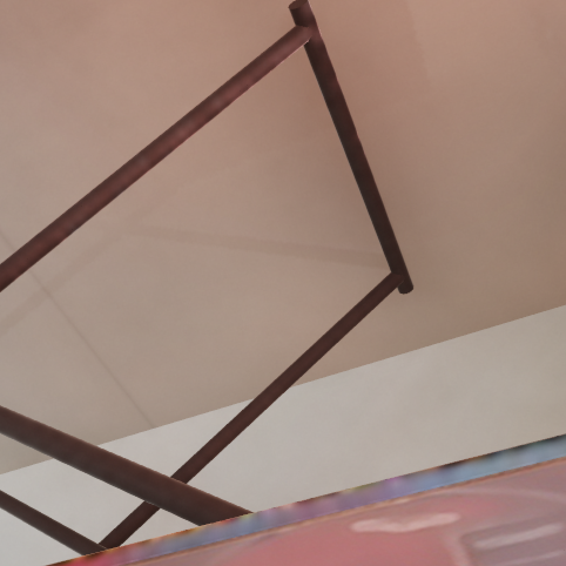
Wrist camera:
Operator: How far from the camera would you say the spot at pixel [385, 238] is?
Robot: 108.6 cm
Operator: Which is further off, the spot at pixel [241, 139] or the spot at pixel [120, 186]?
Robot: the spot at pixel [241, 139]
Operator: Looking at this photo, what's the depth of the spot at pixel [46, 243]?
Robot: 78.2 cm
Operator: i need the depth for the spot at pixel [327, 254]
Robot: 112.5 cm
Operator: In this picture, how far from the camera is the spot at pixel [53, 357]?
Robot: 122.2 cm
